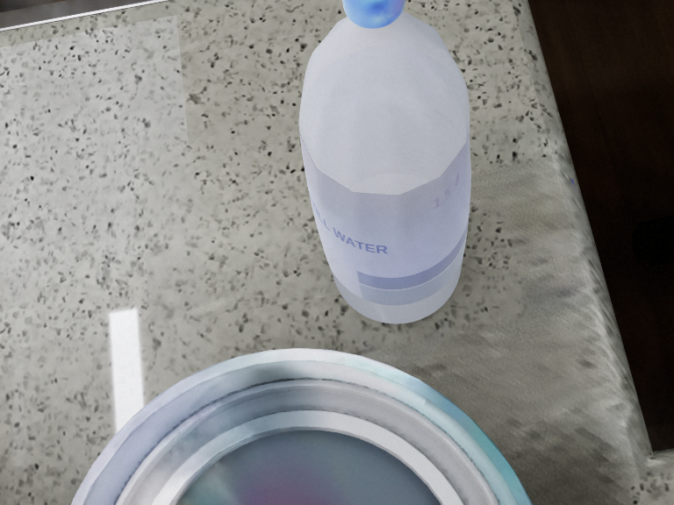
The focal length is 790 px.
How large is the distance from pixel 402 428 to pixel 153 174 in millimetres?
222

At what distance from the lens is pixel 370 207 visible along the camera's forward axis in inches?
11.15

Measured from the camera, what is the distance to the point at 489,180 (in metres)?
0.45

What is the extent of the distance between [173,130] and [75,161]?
6.3cm

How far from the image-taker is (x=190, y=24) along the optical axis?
1.660ft

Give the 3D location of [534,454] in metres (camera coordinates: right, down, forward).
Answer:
(0.100, 0.103, 0.400)

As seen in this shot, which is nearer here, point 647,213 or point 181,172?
point 181,172

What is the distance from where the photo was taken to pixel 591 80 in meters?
1.42

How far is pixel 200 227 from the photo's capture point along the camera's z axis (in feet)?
1.50

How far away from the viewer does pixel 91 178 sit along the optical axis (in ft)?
1.56

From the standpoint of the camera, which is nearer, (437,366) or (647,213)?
(437,366)

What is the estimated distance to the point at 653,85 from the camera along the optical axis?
4.617ft

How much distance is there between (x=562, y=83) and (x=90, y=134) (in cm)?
111.9

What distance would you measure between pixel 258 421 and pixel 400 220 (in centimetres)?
12.8

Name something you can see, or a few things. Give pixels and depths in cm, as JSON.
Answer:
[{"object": "water bottle", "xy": [404, 258], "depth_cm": 32.5}]

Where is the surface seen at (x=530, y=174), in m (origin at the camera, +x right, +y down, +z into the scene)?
(0.111, -0.044, 0.450)

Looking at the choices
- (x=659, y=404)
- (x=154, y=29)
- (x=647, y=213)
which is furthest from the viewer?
(x=647, y=213)

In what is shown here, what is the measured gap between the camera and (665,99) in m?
1.40
